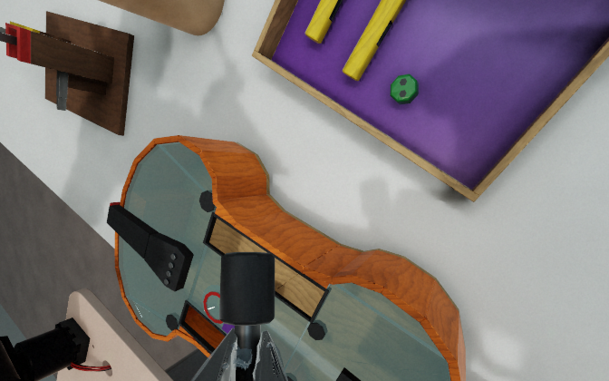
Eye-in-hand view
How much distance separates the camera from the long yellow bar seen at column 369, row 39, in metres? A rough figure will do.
around 0.18 metres

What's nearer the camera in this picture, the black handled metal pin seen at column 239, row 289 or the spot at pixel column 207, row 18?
the black handled metal pin seen at column 239, row 289

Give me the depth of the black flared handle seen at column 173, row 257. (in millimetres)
around 189 millimetres

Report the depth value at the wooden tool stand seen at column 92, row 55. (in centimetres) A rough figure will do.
around 29 centimetres

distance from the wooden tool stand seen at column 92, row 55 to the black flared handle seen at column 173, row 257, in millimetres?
around 221 millimetres

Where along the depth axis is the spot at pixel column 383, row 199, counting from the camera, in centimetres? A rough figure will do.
around 20 centimetres

